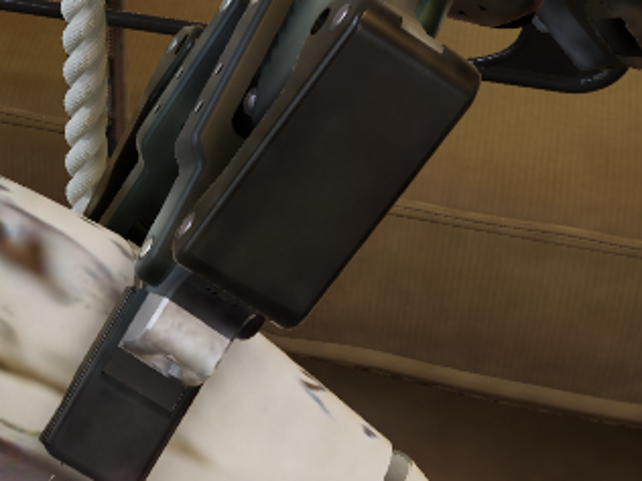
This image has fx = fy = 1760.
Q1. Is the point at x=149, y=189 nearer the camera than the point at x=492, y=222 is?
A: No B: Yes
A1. B

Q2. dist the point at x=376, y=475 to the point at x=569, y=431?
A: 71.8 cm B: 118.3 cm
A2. A

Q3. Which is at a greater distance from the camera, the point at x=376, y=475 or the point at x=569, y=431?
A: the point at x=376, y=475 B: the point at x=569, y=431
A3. B

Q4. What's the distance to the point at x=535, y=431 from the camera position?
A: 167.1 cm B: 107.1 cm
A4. B

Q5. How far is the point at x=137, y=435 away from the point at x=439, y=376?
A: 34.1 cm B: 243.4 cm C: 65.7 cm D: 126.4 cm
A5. C

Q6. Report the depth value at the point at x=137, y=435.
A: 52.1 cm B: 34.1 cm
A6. B

